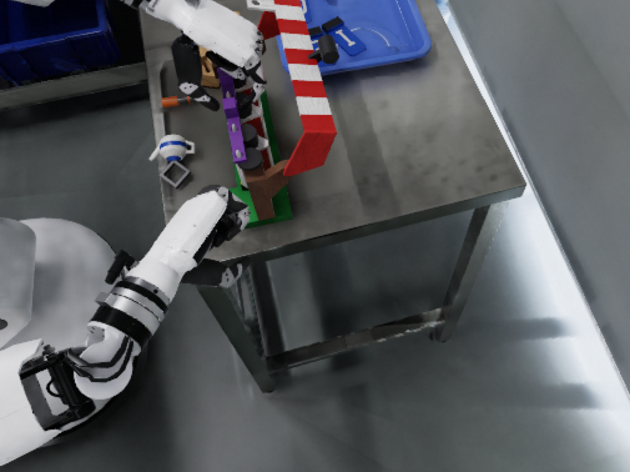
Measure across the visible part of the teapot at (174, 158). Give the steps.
Real size: about 6.8 cm
Edge pixels: (162, 178), (186, 140)
Apparent size = sqrt((186 - 162)^2 + (178 - 140)^2) = 45 px
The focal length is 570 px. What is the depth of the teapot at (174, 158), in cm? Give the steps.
Depth = focal length * real size / apparent size = 570 * 6.8 / 45 = 86.1 cm
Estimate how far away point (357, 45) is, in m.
1.011
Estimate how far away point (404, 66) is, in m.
0.997
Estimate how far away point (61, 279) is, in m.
1.272
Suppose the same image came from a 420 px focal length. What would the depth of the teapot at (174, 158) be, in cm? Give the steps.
Depth = focal length * real size / apparent size = 420 * 6.8 / 45 = 63.5 cm
